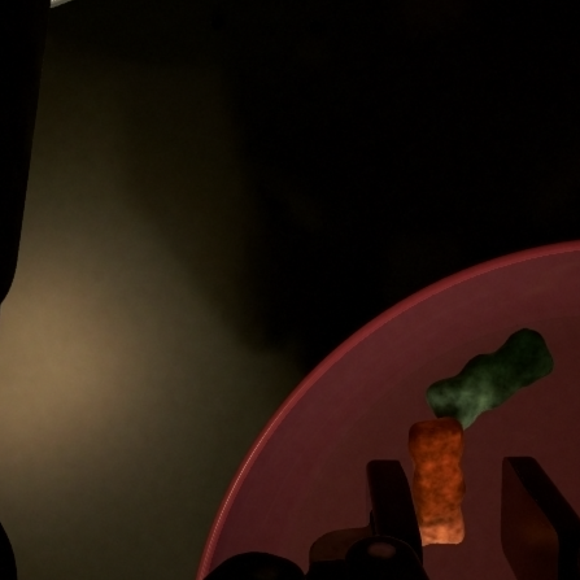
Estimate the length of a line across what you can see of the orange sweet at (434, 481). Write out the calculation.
Real size ≈ 1.2 cm
Endpoints: (412, 483), (464, 479)
Apparent size = sqrt((464 - 412)^2 + (483 - 479)^2) = 52 px
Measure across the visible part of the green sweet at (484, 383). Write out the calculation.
Real size ≈ 3.0 cm
Endpoints: (435, 415), (546, 343)
Apparent size = sqrt((546 - 435)^2 + (415 - 343)^2) = 132 px
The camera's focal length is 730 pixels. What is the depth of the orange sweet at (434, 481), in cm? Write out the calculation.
Distance = focal length * real size / apparent size = 730 * 1.2 / 52 = 16.8 cm
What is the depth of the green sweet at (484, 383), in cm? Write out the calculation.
Distance = focal length * real size / apparent size = 730 * 3.0 / 132 = 16.6 cm
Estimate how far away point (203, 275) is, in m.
0.174
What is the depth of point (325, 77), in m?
0.173
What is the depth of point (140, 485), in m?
0.176
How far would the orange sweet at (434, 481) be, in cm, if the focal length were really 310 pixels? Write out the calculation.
Distance = focal length * real size / apparent size = 310 * 1.2 / 52 = 7.2 cm
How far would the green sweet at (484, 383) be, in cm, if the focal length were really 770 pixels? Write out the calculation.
Distance = focal length * real size / apparent size = 770 * 3.0 / 132 = 17.5 cm
